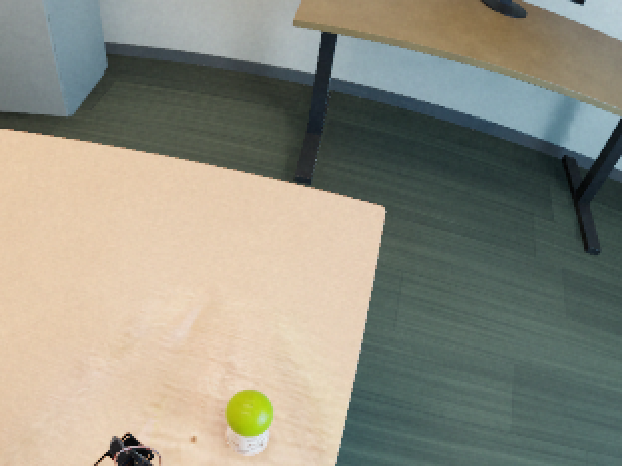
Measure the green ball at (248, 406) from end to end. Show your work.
Actual span ~ 5.9 cm
Edge pixels: (248, 389), (248, 437)
Span in pixels = 437 - 389 = 48 px
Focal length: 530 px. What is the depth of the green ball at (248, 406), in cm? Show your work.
Distance from the camera = focal length * actual span / span in pixels = 530 * 5.9 / 48 = 65.1 cm
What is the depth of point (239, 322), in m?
0.83
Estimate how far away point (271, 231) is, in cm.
93.5
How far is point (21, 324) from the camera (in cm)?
79.6
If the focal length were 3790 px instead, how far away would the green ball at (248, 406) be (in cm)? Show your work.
Distance from the camera = focal length * actual span / span in pixels = 3790 * 5.9 / 48 = 465.9 cm
